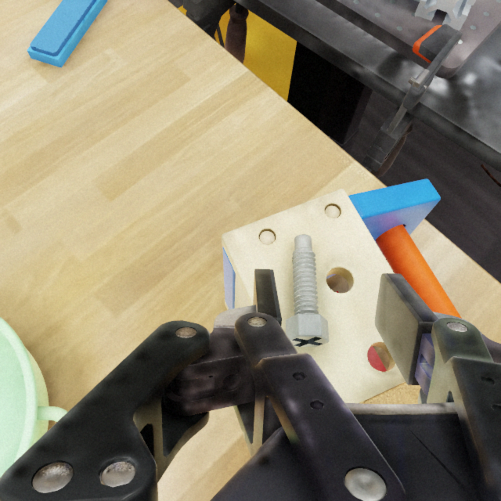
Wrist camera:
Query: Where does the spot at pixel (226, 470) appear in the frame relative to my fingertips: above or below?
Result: below
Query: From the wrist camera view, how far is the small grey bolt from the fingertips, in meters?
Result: 0.045
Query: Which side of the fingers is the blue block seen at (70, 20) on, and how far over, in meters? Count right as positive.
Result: -0.191
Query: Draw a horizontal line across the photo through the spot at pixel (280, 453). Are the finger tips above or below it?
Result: above
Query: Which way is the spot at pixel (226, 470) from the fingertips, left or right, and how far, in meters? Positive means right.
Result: -0.042
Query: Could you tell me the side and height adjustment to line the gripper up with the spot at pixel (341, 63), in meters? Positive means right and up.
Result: [0.066, 0.092]
